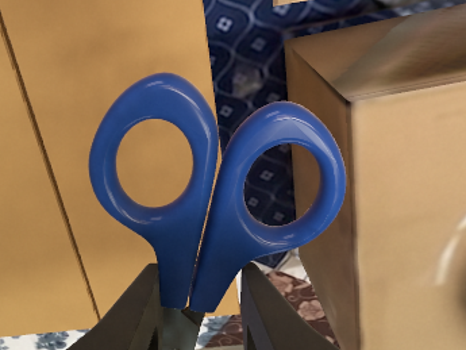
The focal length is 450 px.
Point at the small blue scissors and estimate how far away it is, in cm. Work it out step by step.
Pixel: (187, 218)
Opposite edges: (93, 137), (241, 267)
Span in pixels = sqrt((241 - 93)^2 + (267 - 137)^2) = 197 px
Actual span: about 4.4 cm
Depth = focal length * actual span / span in pixels = 450 * 4.4 / 197 = 10.1 cm
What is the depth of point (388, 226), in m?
0.22
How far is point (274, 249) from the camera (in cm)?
9.9
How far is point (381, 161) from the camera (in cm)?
20.1
